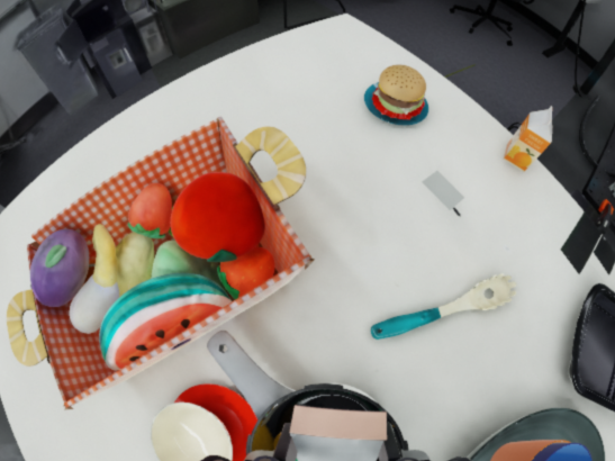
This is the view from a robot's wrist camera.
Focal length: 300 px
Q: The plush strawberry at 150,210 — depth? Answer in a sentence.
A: It's roughly 26.6 cm from the lens.
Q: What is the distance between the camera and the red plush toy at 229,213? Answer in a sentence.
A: I'd say 23.8 cm.
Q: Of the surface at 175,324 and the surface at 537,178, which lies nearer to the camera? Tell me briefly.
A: Looks like the surface at 175,324.
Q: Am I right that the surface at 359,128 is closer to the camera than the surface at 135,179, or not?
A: nope
